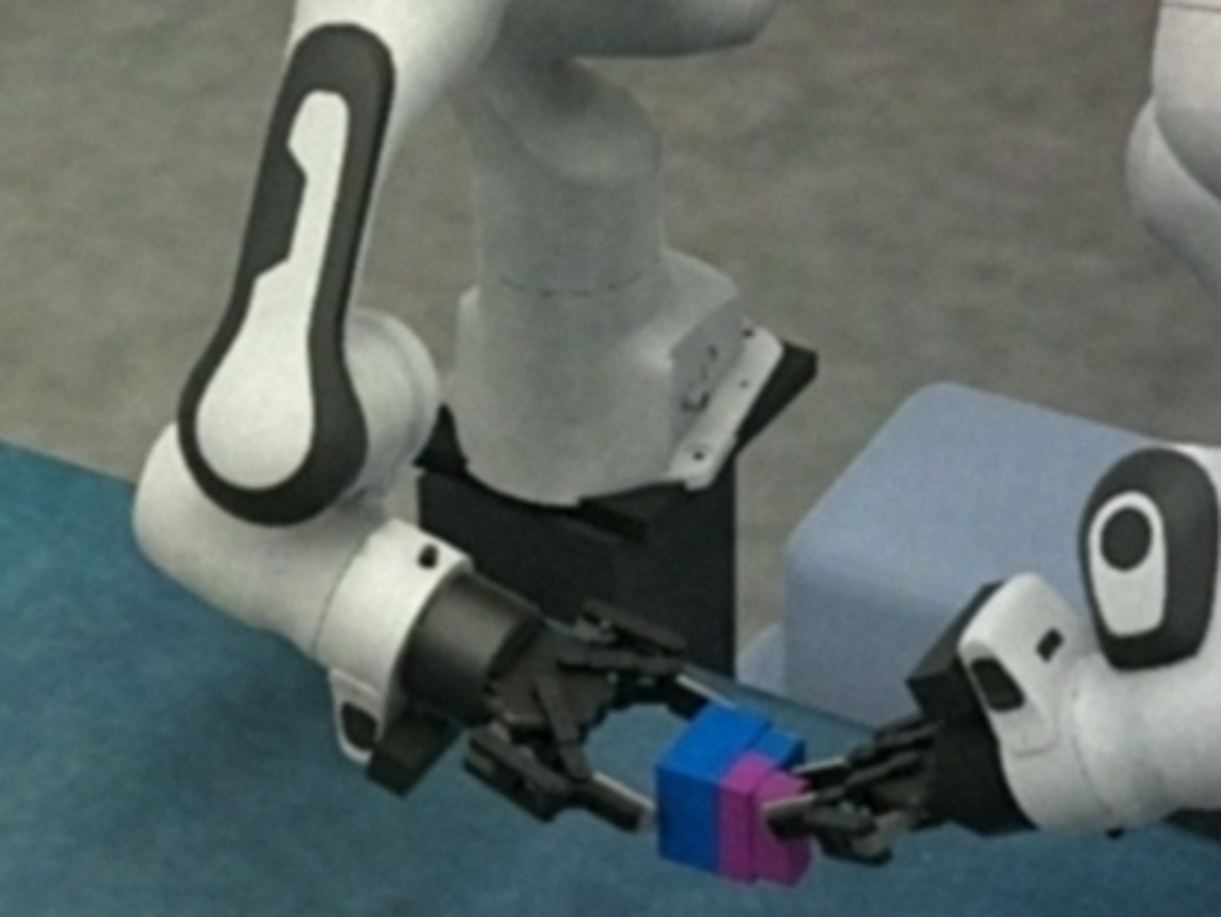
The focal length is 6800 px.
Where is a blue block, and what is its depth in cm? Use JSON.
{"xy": [694, 759], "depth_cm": 355.5}
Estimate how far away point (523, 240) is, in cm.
396.4
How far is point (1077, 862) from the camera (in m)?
3.77
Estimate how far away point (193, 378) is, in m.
3.54
